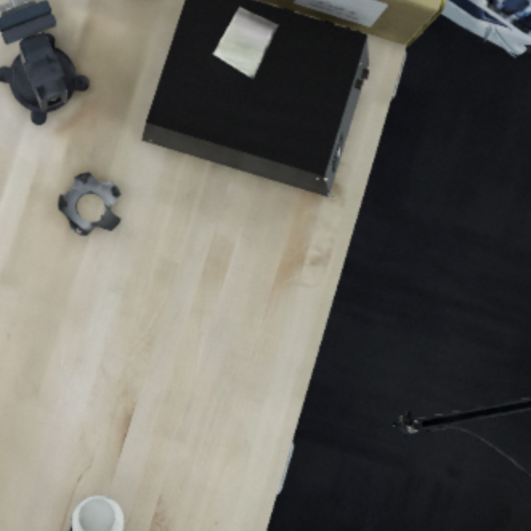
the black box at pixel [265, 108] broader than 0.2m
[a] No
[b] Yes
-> b
